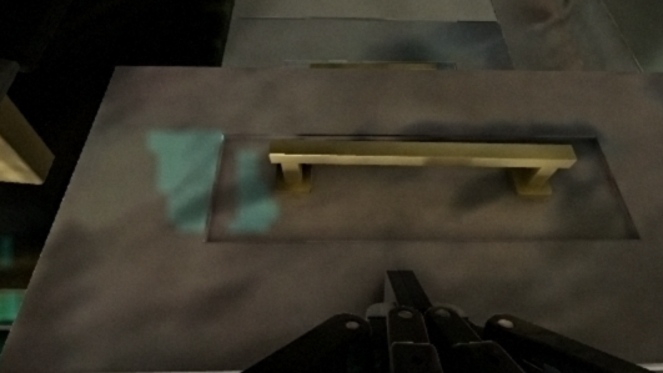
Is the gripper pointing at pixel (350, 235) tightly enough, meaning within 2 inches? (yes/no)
Yes
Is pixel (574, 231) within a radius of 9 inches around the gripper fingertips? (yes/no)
Yes
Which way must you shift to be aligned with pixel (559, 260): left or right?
Right
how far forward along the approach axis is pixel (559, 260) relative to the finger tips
About 0.6 inches
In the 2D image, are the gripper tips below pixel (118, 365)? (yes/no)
No
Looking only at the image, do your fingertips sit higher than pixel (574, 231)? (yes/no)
No
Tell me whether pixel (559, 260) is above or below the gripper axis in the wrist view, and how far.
Up: 0.3 inches
